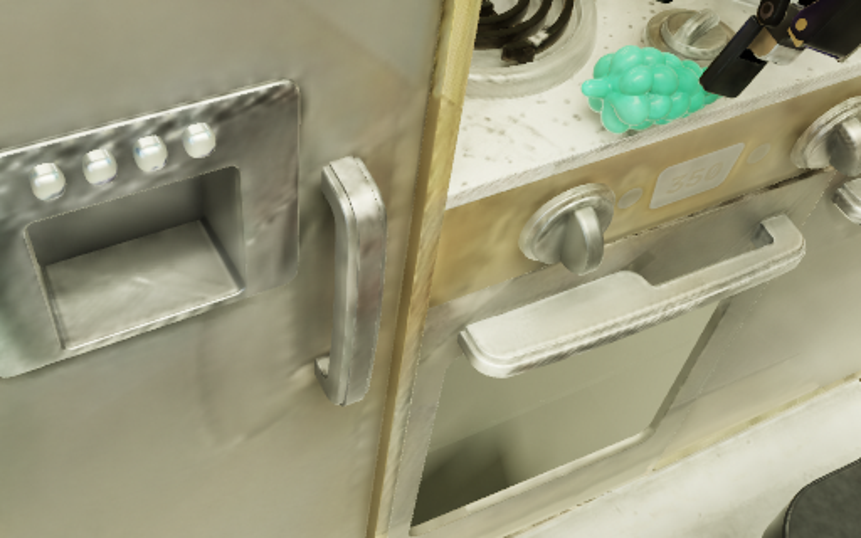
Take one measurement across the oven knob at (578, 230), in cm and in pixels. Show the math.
True size ≈ 3.1 cm
Edge pixels: (546, 220), (603, 239)
Size in the image = √((603 - 546)² + (239 - 220)²) = 60 px
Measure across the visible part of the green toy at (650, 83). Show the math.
True size ≈ 5.3 cm
Edge pixels: (596, 112), (692, 61)
Size in the image = √((692 - 596)² + (112 - 61)²) = 109 px
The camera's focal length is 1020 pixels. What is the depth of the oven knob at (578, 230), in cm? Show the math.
Distance from the camera = focal length × true size / size in the image = 1020 × 3.1 / 60 = 52.7 cm
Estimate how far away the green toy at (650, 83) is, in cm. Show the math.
Distance from the camera = focal length × true size / size in the image = 1020 × 5.3 / 109 = 49.6 cm
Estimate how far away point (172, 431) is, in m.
0.526
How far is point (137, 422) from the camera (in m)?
0.504
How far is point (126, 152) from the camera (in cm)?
36.1
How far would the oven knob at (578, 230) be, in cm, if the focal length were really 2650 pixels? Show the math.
Distance from the camera = focal length × true size / size in the image = 2650 × 3.1 / 60 = 136.9 cm
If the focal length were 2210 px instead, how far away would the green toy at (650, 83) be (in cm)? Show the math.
Distance from the camera = focal length × true size / size in the image = 2210 × 5.3 / 109 = 107.5 cm
